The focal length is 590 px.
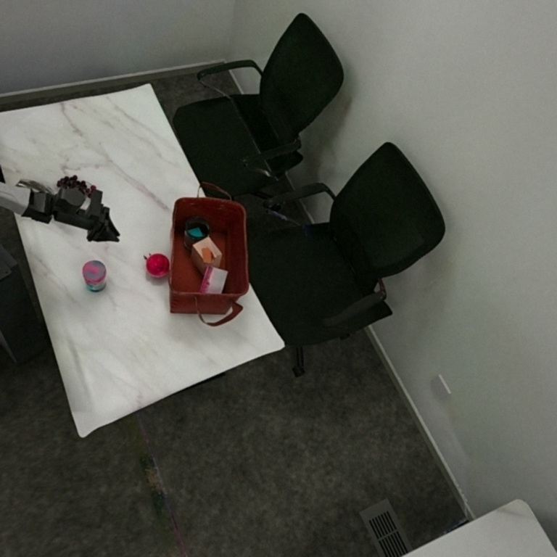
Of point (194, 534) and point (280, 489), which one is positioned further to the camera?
point (280, 489)

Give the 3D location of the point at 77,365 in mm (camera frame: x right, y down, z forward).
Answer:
(-617, 267, 1801)

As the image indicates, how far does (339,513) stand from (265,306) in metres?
0.929

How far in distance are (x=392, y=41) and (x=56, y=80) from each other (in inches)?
75.52

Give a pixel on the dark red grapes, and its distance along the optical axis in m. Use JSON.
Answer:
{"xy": [81, 188], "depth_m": 2.055}

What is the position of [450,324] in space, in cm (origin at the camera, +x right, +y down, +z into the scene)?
(66.9, 17.9, 227.4)

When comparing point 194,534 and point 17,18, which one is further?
point 17,18

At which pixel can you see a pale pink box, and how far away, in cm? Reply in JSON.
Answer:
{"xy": [206, 252], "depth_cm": 196.8}

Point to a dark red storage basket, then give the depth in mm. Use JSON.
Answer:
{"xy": [228, 221], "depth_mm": 2076}

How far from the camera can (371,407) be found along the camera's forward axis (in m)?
2.706

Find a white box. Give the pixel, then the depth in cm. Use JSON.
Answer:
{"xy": [210, 284], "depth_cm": 193.2}

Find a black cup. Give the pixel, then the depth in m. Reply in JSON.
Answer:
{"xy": [190, 225], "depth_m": 2.048}

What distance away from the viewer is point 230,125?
278.8 centimetres

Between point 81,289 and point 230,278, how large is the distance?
1.607ft

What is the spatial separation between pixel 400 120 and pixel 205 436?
150.7cm

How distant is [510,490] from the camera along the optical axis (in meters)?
2.230

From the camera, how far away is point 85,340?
184.3cm

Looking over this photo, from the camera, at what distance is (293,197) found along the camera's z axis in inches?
93.98

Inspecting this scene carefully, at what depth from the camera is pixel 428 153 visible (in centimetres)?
210.4

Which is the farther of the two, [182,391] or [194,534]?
[182,391]

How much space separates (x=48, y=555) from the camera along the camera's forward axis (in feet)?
7.100

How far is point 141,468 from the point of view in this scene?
7.794 feet

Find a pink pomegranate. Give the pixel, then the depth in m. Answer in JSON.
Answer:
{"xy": [153, 262], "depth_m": 1.942}
